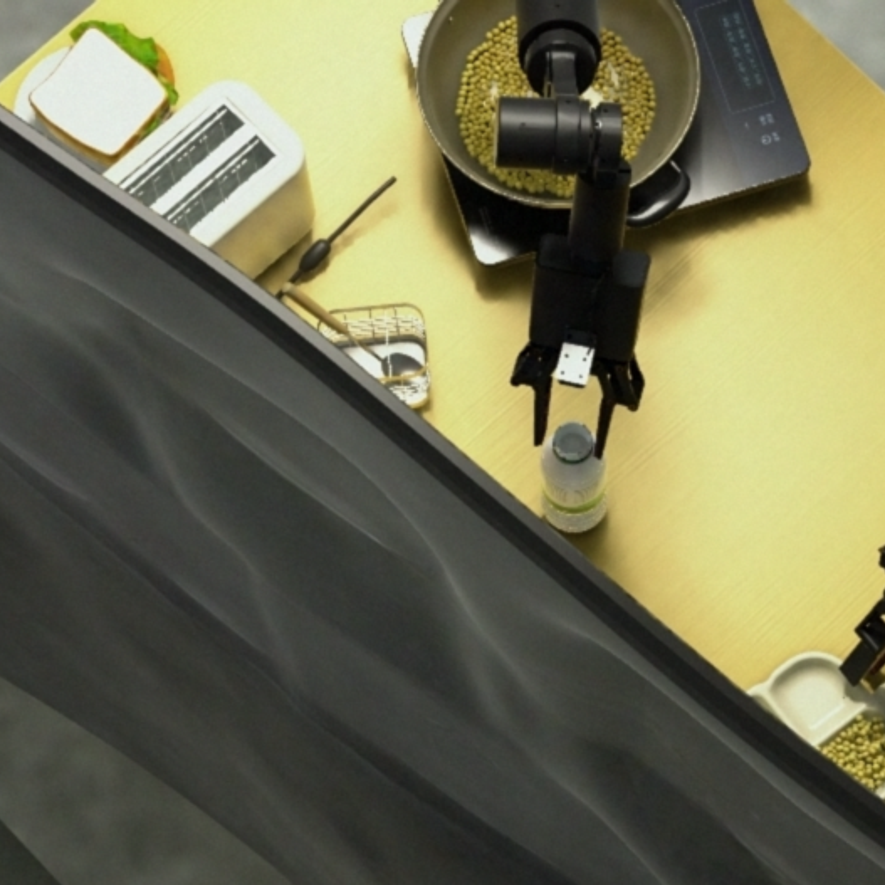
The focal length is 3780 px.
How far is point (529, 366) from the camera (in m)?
3.31
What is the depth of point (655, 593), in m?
3.53
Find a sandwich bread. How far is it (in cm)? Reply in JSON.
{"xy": [125, 101], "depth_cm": 363.7}
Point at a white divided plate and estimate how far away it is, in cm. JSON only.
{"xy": [803, 707], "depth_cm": 349.3}
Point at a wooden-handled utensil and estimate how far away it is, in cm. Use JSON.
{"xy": [316, 311], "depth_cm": 349.5}
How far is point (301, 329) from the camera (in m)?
2.13
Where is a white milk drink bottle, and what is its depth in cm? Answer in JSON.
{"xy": [576, 471], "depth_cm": 340.4}
